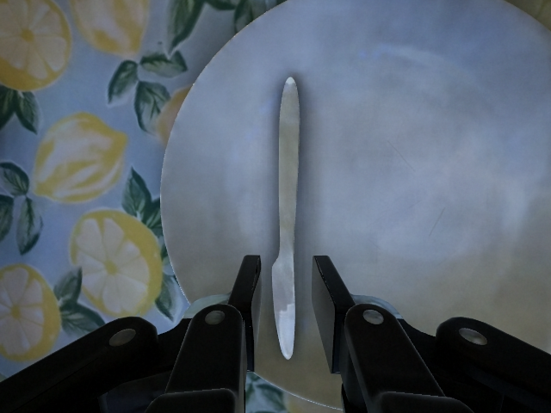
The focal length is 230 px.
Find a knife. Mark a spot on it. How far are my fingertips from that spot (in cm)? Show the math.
Where the fingertips would meet: pixel (286, 276), depth ~ 10.1 cm
Knife: pixel (283, 294), depth ~ 12.8 cm
Ahead = object depth - fingertip depth = 12.8 - 10.1 = 2.7 cm
Right of the fingertips ~ 0.0 cm
Down from the fingertips ~ 1.8 cm
Total distance = sqrt(ahead**2 + right**2 + down**2) = sqrt(2.7**2 + 0.0**2 + 1.8**2) = 3.2 cm
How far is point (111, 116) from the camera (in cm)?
16.8
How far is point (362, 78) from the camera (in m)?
0.13
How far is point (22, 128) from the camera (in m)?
0.18
